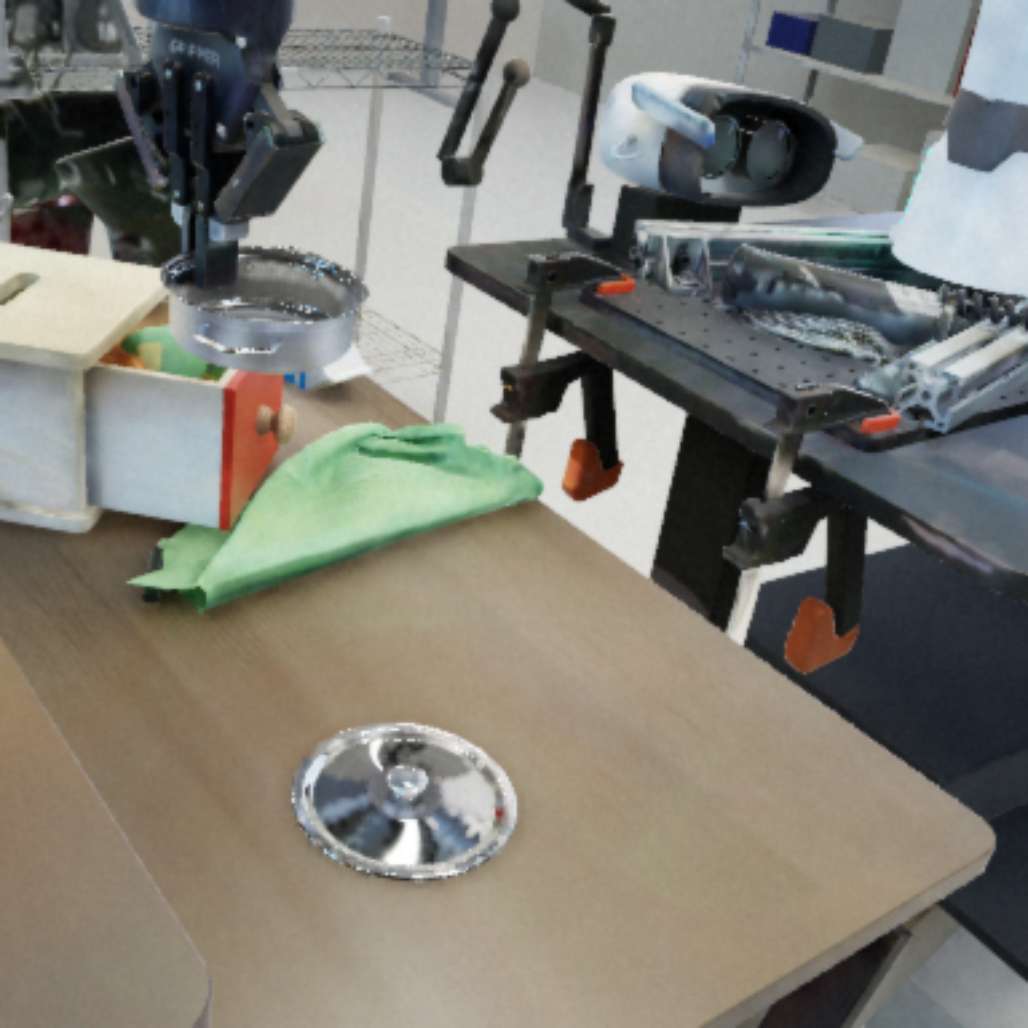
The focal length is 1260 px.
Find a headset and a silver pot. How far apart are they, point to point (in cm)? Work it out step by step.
Headset: pixel (710, 156), depth ≈ 106.3 cm
Silver pot: pixel (274, 301), depth ≈ 65.8 cm
Difference across the image ≈ 36.7 cm
Depth difference = 106.3 − 65.8 = 40.5 cm
Distance = √(difference across the image² + depth difference²) = √(36.7² + 40.5²) = 54.7 cm
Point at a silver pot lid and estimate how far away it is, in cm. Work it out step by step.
Pixel: (365, 777)
Edges: (292, 801), (516, 801)
Apparent span = 516 − 292 = 224 px
Actual span ≈ 9.8 cm
Depth = focal length × actual span ÷ apparent span = 1260 × 9.8 ÷ 224 = 55.1 cm
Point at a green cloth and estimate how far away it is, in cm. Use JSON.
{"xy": [319, 507], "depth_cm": 74.7}
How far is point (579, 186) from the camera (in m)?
1.149
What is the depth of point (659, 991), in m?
0.476
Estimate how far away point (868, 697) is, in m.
1.364
